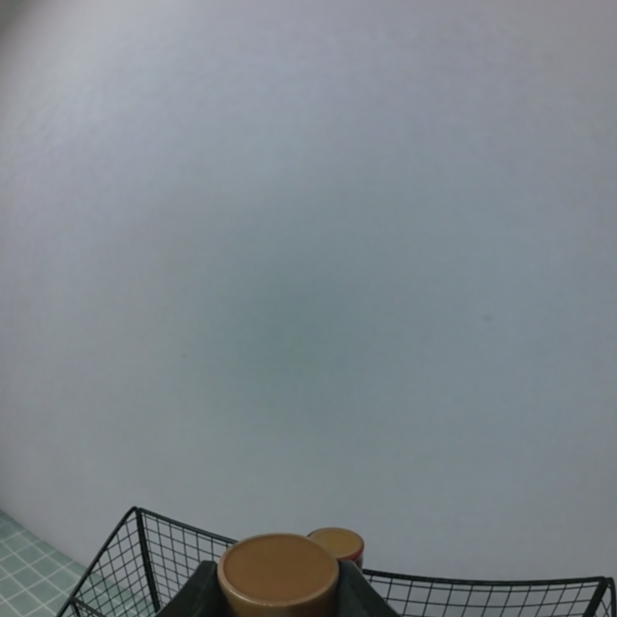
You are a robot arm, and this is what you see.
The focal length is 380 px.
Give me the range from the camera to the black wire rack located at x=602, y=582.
Approx. 140 mm
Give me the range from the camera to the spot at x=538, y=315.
Approx. 251 mm
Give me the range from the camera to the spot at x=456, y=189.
Approx. 268 mm
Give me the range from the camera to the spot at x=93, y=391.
Approx. 377 mm
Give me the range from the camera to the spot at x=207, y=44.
Approx. 329 mm
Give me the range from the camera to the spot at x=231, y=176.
Approx. 321 mm
